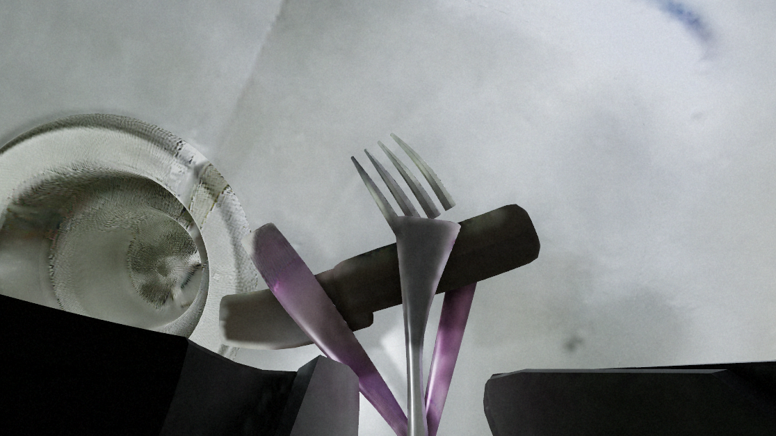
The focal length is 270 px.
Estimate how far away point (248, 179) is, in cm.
10.5
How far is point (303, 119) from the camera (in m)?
0.102
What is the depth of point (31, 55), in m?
0.103
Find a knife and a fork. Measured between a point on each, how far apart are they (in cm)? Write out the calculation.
Knife: pixel (496, 243), depth ≈ 8.7 cm
Fork: pixel (331, 327), depth ≈ 9.0 cm
Gap across the image ≈ 6.1 cm
Depth gap = 9.0 - 8.7 = 0.3 cm
Distance = √(gap across the image² + depth gap²) = √(6.1² + 0.3²) = 6.1 cm
